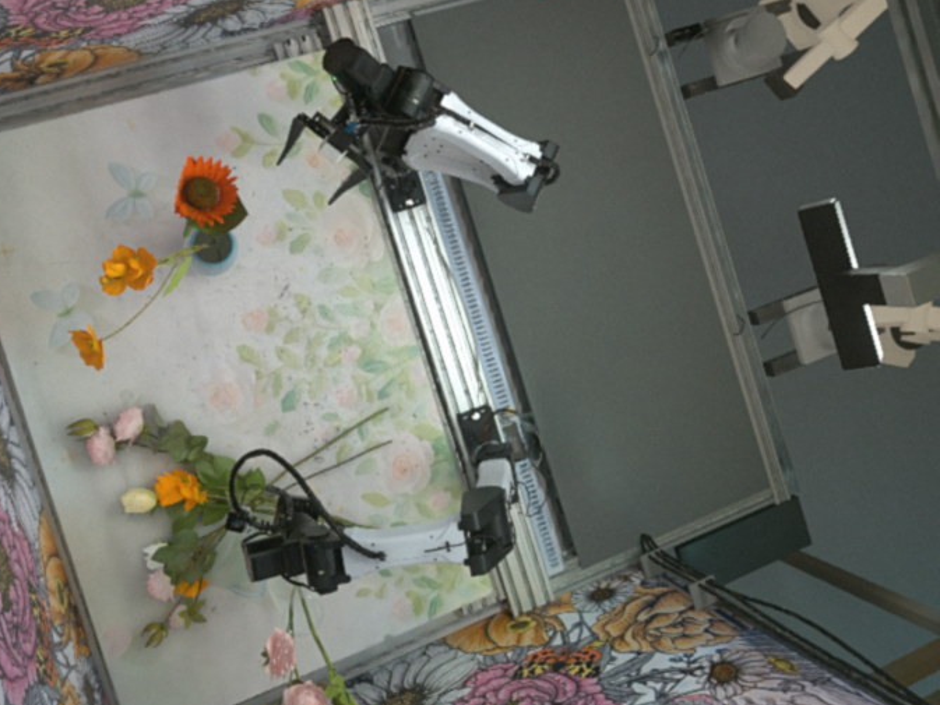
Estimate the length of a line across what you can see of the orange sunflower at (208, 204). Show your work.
Real size ≈ 10.0 cm
Edges: (177, 186), (241, 223)
Apparent size = √((241 - 177)² + (223 - 186)²) = 74 px
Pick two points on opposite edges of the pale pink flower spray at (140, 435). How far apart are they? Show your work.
Real size ≈ 23.1 cm
Edges: (67, 434), (206, 436)
Apparent size = √((206 - 67)² + (436 - 434)²) = 139 px
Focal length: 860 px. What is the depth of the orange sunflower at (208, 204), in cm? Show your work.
Distance from the camera = focal length · real size / apparent size = 860 · 10.0 / 74 = 116.2 cm
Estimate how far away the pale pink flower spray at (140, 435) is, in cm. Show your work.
Distance from the camera = focal length · real size / apparent size = 860 · 23.1 / 139 = 142.9 cm
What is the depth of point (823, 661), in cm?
120.6
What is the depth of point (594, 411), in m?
1.737
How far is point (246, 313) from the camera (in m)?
1.581
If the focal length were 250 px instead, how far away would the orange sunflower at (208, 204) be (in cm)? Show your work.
Distance from the camera = focal length · real size / apparent size = 250 · 10.0 / 74 = 33.8 cm
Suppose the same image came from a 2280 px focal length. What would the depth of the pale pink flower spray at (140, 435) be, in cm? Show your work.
Distance from the camera = focal length · real size / apparent size = 2280 · 23.1 / 139 = 378.9 cm
